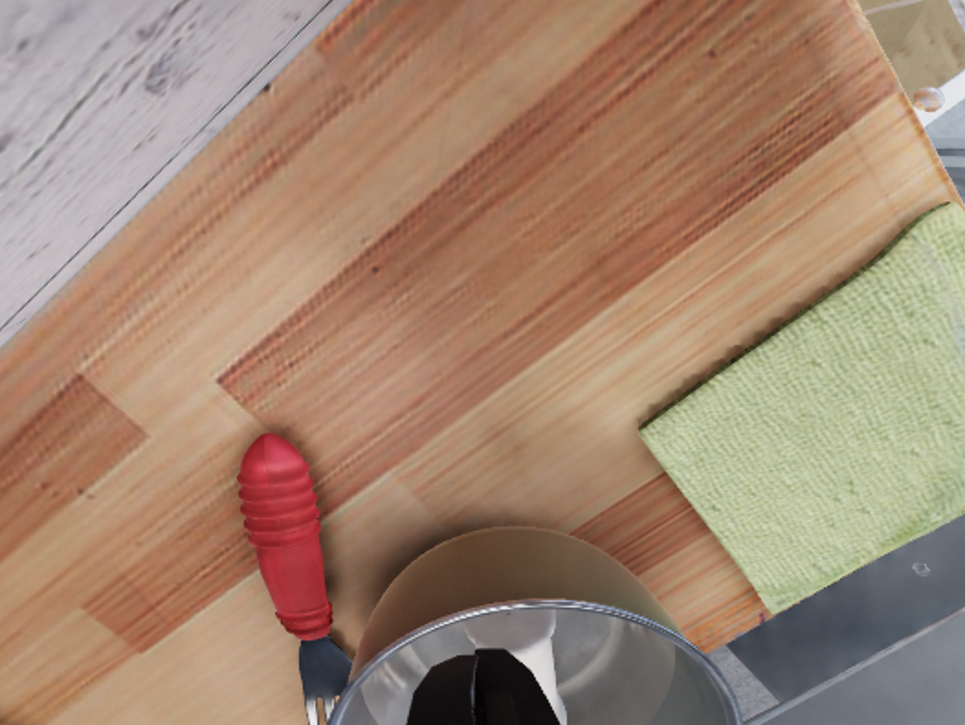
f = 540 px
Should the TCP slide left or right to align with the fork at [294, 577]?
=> Left.
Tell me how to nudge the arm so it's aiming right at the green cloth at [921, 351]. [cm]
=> Right by 13.9 cm, up by 6.8 cm.
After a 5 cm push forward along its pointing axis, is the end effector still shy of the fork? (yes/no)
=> Yes.
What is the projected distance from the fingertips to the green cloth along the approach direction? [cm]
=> 5.5 cm.
